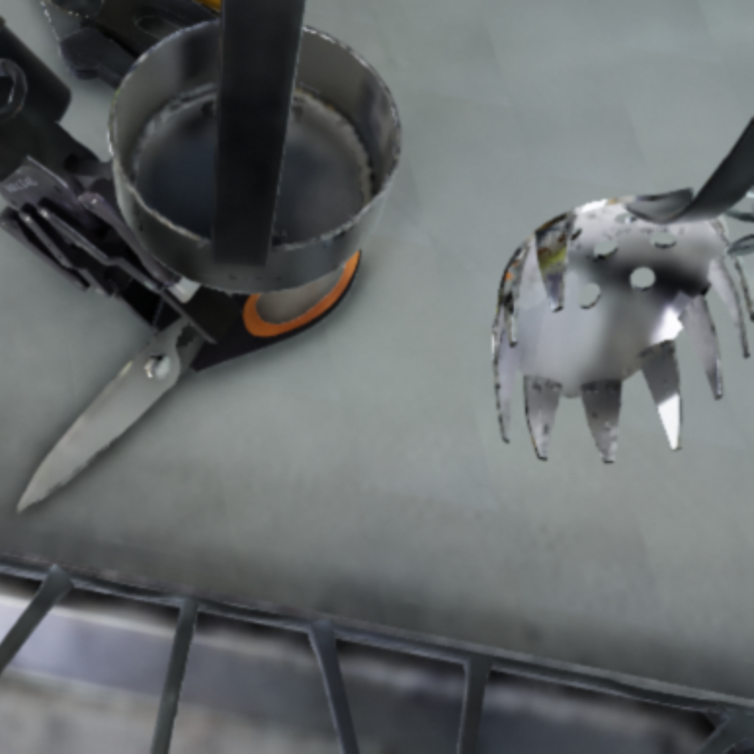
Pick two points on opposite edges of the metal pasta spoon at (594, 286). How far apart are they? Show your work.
Real size ≈ 4.9 cm
Edges: (500, 284), (736, 290)
Size in the image = sqrt((736 - 500)^2 + (290 - 284)^2) = 236 px
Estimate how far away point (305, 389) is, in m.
0.699
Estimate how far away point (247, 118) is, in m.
0.220
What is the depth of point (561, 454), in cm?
68.9
